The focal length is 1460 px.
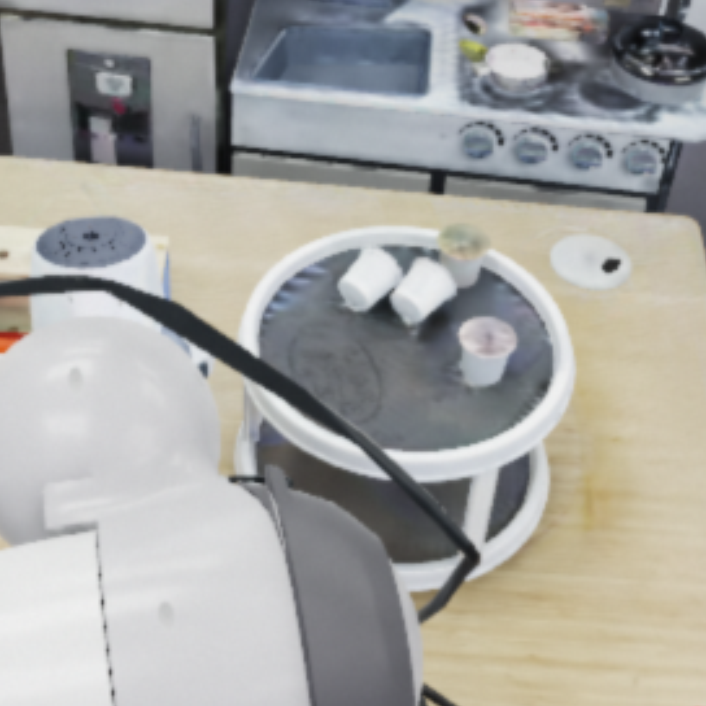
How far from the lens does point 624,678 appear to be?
131.5 cm

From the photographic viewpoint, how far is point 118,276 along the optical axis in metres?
0.90

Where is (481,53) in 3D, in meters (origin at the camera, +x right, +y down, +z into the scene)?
(0.169, -0.395, 1.905)

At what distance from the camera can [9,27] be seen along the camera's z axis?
182.9 cm

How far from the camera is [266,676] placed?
49.0 cm

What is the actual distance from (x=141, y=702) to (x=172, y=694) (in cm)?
1.0

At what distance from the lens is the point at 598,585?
4.533 ft

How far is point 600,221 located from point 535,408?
1.694ft

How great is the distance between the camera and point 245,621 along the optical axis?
49.4 cm

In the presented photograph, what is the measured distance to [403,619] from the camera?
0.51 m

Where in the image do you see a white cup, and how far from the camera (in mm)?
[486, 367], 1287 mm

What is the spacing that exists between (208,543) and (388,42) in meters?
1.56

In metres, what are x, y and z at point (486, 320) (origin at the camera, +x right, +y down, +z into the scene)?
(0.119, -0.029, 1.303)

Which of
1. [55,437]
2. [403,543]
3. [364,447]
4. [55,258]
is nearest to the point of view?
[364,447]

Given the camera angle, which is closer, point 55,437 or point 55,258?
point 55,437

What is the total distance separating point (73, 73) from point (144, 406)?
1398mm

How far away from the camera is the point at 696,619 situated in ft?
4.47
